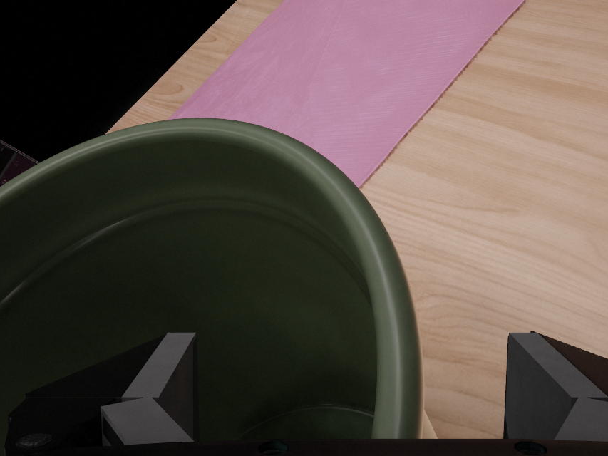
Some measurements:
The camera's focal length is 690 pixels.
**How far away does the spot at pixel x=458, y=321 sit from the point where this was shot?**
around 380 mm

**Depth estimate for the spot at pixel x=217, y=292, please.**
around 309 mm

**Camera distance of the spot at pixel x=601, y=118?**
around 422 mm

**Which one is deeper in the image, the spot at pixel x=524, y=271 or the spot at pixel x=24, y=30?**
the spot at pixel x=24, y=30

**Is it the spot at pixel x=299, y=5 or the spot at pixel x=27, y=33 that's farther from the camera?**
the spot at pixel x=27, y=33

